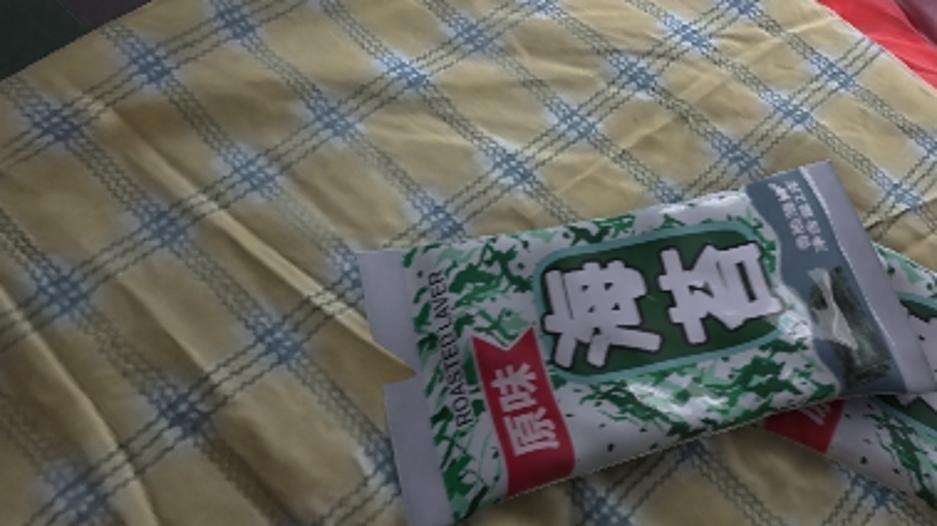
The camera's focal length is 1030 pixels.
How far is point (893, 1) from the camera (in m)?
0.59
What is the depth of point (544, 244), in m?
0.30
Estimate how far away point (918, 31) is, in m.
0.59
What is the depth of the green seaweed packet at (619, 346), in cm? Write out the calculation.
True span ≈ 14.7 cm
Opposite edges: (384, 394), (894, 292)
Apparent span = √((894 - 384)² + (394 - 292)²) = 520 px
Distance = focal length × true span / apparent span = 1030 × 14.7 / 520 = 29.1 cm
